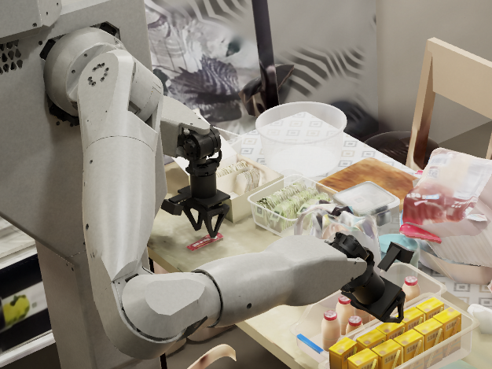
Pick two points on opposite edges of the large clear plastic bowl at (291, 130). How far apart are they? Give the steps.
Real size ≈ 20.9 cm
Edges: (257, 130), (342, 144)
Size in the image = sqrt((342 - 257)^2 + (144 - 130)^2) = 86 px
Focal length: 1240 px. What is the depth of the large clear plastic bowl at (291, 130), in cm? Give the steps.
Distance from the camera = focal length * real size / size in the image = 1240 * 20.9 / 86 = 301.3 cm
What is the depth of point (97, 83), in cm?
203.1
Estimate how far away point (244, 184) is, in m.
2.923
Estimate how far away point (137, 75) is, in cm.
203.0
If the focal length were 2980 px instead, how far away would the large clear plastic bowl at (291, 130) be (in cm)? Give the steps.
Distance from the camera = focal length * real size / size in the image = 2980 * 20.9 / 86 = 724.2 cm
